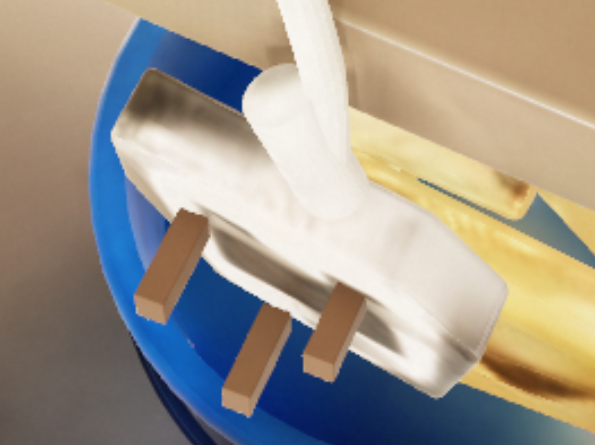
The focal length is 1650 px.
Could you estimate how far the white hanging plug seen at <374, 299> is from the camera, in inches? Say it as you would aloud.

Eleven inches

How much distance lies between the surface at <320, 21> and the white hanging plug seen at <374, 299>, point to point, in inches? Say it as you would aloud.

Two inches

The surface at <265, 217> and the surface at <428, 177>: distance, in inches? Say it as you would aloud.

Fifteen inches

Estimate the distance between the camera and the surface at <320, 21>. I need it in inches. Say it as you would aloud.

Nine inches

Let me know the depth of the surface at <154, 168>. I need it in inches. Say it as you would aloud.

Eleven inches

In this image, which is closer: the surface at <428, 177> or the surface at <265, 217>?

The surface at <265, 217>

